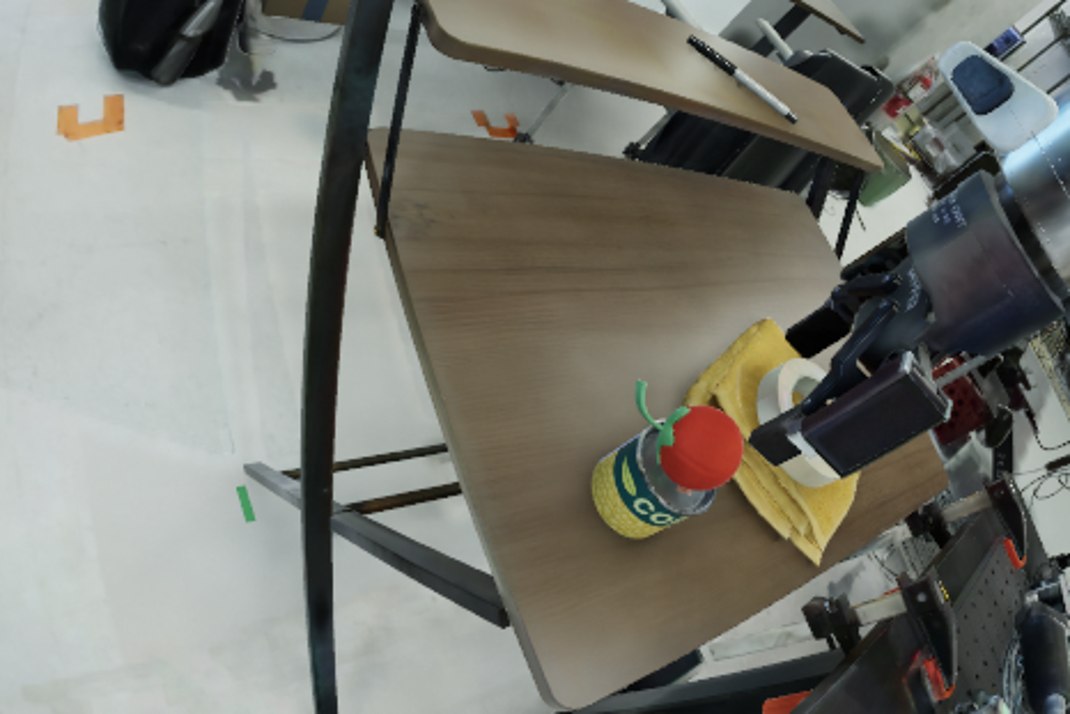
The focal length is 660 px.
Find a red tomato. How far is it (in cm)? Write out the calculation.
Pixel: (692, 455)
Edge pixels: (657, 441), (730, 415)
Span in the image = √((730 - 657)² + (441 - 415)²) = 77 px
Real span ≈ 4.8 cm
Depth = focal length × real span / span in the image = 660 × 4.8 / 77 = 41.1 cm
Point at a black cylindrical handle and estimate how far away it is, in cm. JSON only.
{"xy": [1059, 676], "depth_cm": 46.7}
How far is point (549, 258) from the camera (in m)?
0.522
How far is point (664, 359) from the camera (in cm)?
54.6
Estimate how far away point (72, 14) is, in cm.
103.7
